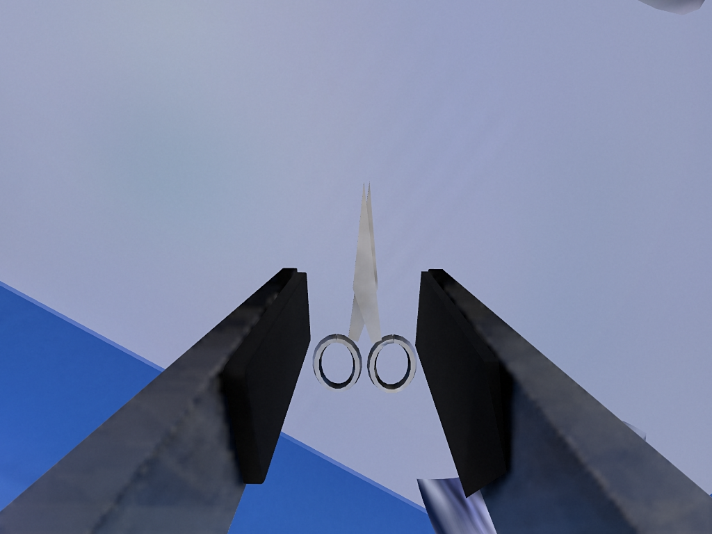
Query: Work out how far the silver scissors at pixel (363, 300) is from the camera's viewpoint. No need to be exact.
Result: 4 inches
Query: Work out how far point (662, 65) is from the camera's viewpoint. No need to be exact.
Result: 3 inches
Query: Work out how far point (49, 461) is from the camera's viewpoint. No need to be exact.
Result: 3 inches
Query: Work out how far point (562, 310) is from the camera's viewpoint. No need to be exact.
Result: 4 inches
Query: Work out how far point (12, 163) is from the camera's viewpoint. No need to be exact.
Result: 4 inches
Query: Work out how far point (145, 12) is from the camera's viewpoint. No need to be exact.
Result: 3 inches
Query: How far into the scene is point (500, 3), counting from the camera? No need to be exact.
Result: 3 inches
